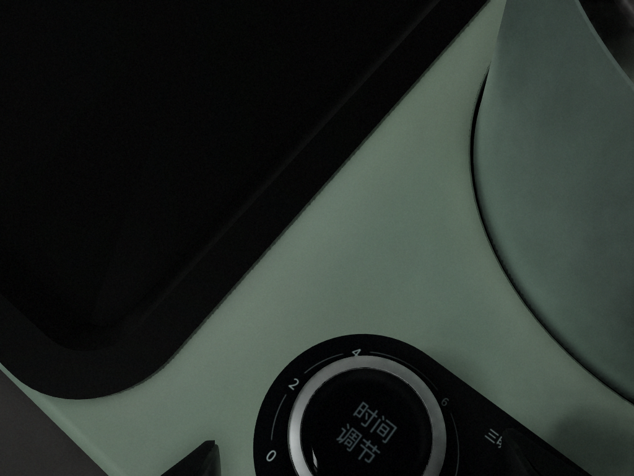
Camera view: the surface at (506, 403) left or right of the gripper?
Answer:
right
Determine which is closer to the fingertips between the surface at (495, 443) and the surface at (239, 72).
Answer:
the surface at (495, 443)
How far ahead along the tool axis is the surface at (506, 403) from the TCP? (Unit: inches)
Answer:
1.0 in
